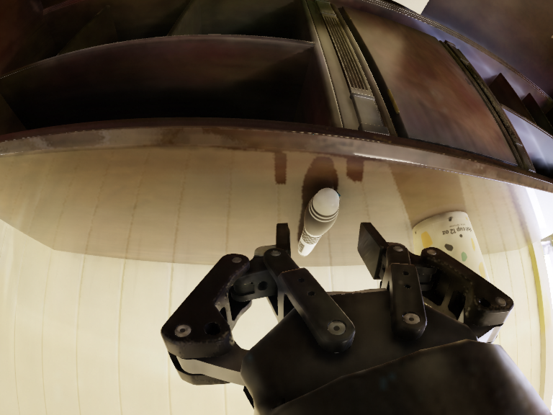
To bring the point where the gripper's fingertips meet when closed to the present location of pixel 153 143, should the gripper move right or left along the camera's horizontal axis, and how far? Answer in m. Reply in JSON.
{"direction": "left", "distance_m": 0.091}

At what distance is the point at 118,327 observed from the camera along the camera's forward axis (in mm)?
312

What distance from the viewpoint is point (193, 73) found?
200mm

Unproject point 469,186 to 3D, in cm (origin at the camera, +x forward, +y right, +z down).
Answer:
(15.0, 14.1, -1.6)

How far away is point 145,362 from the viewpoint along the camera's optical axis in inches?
11.70

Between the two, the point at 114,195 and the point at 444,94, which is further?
the point at 444,94

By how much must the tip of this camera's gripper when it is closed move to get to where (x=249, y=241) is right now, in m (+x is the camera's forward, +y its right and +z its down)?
(0.075, -0.058, 0.014)

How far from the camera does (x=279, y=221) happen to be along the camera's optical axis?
0.659 ft

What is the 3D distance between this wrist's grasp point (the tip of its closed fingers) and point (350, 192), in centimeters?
3.5

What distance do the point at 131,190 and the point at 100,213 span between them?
6.5cm

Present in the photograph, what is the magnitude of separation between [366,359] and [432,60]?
29.2cm

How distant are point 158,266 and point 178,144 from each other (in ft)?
1.018

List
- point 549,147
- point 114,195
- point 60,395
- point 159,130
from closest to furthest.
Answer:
point 159,130 → point 114,195 → point 60,395 → point 549,147

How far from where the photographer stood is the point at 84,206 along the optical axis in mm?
167

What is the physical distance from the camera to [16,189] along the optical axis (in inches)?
5.24

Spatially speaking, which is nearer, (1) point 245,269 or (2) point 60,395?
(1) point 245,269

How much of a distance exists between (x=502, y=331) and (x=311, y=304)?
25.20 inches

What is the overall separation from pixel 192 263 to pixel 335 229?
0.706 ft

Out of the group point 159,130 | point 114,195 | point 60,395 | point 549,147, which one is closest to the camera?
point 159,130

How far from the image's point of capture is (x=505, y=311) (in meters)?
0.067

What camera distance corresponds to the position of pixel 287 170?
13.5cm

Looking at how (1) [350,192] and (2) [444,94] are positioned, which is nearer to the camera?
(1) [350,192]

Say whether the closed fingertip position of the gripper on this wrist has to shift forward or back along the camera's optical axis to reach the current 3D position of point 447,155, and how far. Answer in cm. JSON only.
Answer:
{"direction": "back", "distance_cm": 4.1}

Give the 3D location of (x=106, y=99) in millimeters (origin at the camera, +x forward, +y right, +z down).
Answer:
(209, -177, -112)

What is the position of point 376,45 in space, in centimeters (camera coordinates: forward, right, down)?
(20.0, 9.6, -15.6)

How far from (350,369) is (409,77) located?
0.222 metres

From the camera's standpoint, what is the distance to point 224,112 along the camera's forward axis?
0.248 metres
